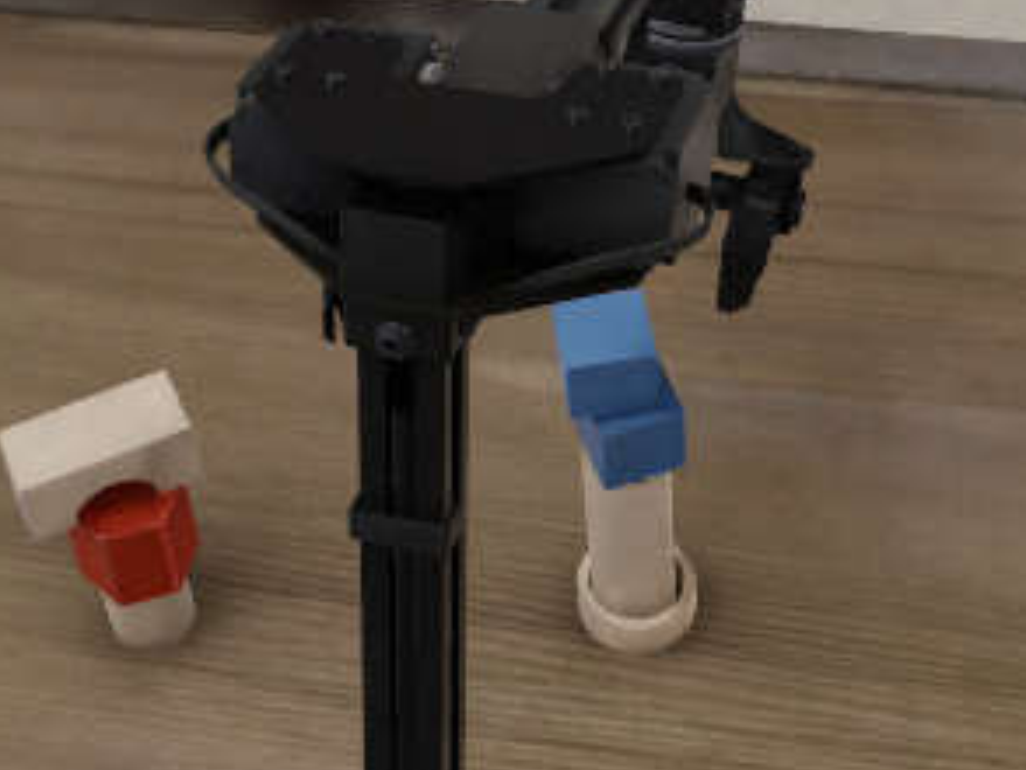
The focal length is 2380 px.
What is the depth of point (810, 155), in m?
0.82
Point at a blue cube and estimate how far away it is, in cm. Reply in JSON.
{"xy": [621, 463], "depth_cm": 79.4}
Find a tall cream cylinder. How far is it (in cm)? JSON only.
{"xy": [614, 537], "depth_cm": 82.5}
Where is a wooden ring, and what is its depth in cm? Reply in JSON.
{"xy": [677, 624], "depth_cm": 85.4}
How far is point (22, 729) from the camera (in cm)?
85.6
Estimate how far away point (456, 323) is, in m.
0.51
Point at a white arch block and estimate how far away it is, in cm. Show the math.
Pixel: (117, 442)
Opposite edges: (14, 487), (188, 422)
Size in the image = sqrt((188 - 14)^2 + (487 - 422)^2) = 186 px
Physical size: about 6.3 cm
Distance from the camera = focal length * physical size / size in the image = 2380 * 6.3 / 186 = 80.6 cm
